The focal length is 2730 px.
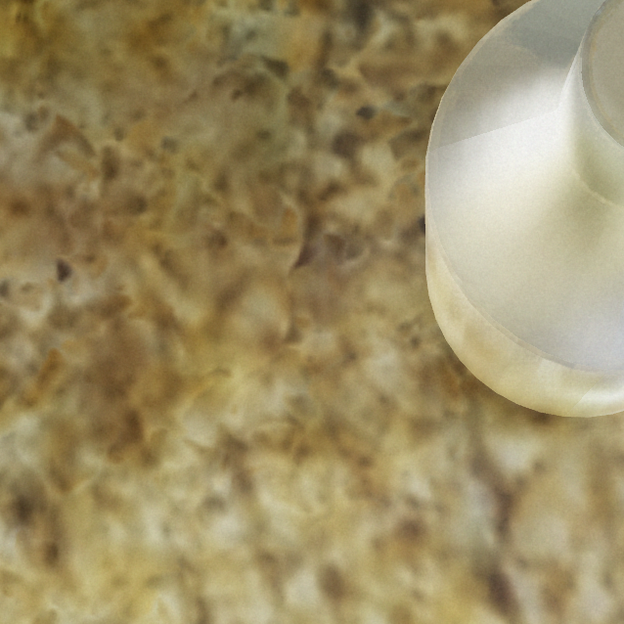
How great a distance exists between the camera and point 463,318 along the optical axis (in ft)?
1.854

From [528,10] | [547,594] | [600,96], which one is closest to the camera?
[600,96]

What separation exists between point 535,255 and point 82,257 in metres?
0.226

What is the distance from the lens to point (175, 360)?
26.85 inches

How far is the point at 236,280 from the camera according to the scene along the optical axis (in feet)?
2.241

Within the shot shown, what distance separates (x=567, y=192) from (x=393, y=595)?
0.236 meters

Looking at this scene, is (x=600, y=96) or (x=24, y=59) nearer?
(x=600, y=96)

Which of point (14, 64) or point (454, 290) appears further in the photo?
point (14, 64)

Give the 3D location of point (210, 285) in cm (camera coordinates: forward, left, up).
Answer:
(68.3, 2.5, 0.7)

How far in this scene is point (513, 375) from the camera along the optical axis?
59.2 centimetres

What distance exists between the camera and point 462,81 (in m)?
0.507

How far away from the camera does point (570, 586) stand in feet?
2.207

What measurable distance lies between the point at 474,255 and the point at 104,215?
8.00 inches

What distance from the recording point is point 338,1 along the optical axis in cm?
68.8

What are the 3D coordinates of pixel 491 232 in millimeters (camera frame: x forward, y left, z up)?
(490, -32, 14)

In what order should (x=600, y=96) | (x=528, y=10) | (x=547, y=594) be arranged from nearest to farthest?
(x=600, y=96) → (x=528, y=10) → (x=547, y=594)

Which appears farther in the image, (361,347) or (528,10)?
(361,347)

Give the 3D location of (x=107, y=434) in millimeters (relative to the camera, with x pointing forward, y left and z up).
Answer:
(681, 51, -31)

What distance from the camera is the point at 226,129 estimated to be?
0.687 metres

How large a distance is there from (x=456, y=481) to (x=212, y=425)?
62 millimetres

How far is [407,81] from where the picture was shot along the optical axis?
0.686 m

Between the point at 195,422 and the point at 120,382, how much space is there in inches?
0.83

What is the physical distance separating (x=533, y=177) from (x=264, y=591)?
23.5cm
